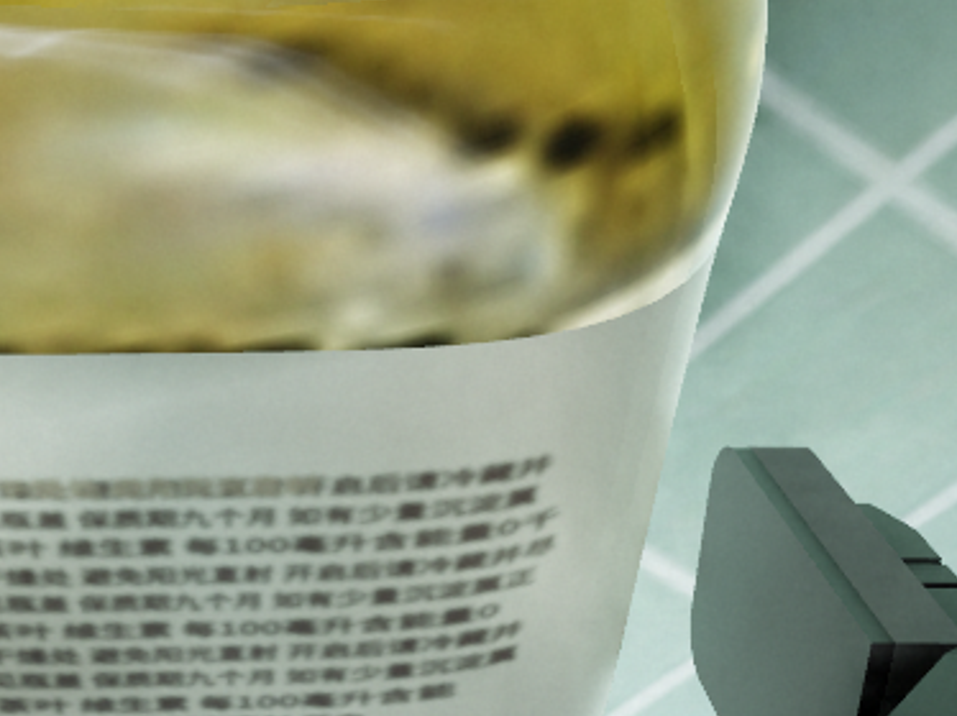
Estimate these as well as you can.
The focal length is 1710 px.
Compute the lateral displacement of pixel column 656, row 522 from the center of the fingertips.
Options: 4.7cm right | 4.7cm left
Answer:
4.7cm right
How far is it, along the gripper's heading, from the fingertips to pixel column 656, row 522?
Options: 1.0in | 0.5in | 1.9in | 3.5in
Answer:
1.0in
